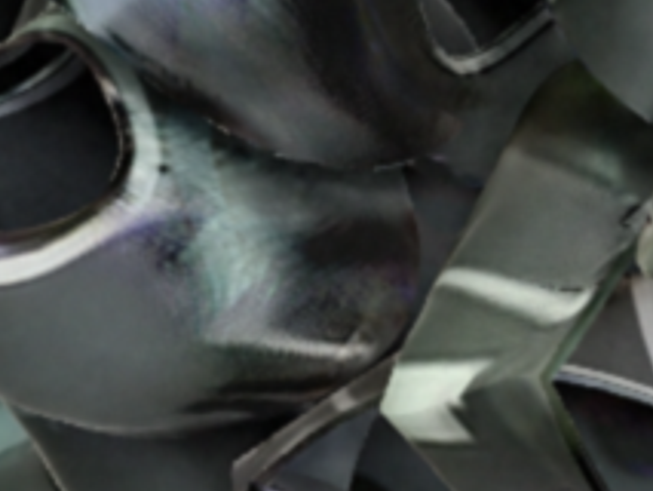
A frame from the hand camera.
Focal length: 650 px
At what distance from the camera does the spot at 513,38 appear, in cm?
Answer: 20.3 centimetres
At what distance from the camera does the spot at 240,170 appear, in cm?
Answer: 17.3 centimetres
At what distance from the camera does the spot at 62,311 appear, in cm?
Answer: 14.9 centimetres
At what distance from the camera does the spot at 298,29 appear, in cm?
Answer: 17.5 centimetres
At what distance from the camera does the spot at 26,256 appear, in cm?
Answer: 14.9 centimetres
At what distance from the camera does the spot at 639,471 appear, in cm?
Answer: 18.2 centimetres
